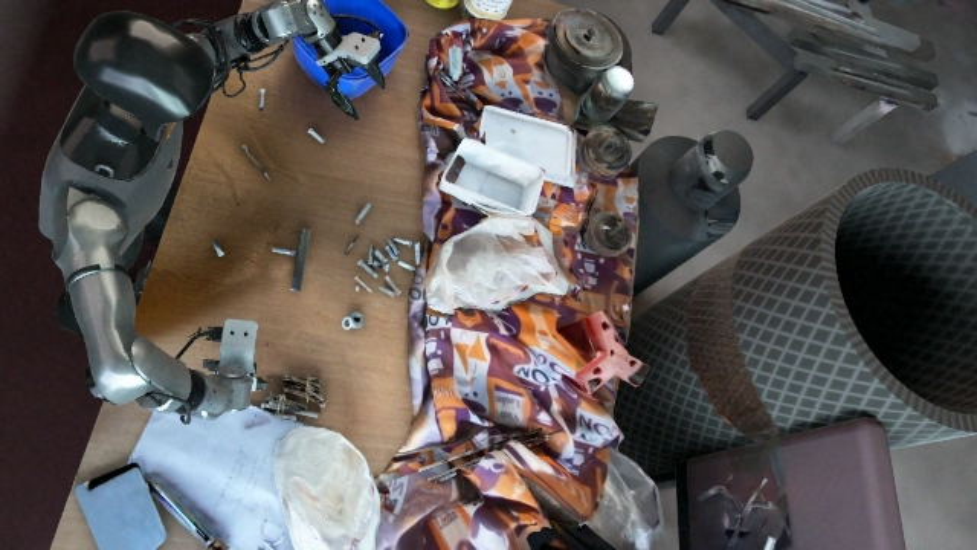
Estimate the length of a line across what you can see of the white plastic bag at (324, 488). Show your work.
Actual size ≈ 15.6 cm
Opposite edges: (277, 488), (377, 488)
Apparent size = 377 - 277 = 100 px
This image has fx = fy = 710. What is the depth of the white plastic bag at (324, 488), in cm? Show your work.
Depth = focal length * actual size / apparent size = 710 * 15.6 / 100 = 110.8 cm
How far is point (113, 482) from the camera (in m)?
1.06
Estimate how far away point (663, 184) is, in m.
1.77
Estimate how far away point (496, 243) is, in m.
1.39
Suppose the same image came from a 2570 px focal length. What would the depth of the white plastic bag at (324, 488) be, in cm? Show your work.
Depth = focal length * actual size / apparent size = 2570 * 15.6 / 100 = 400.9 cm
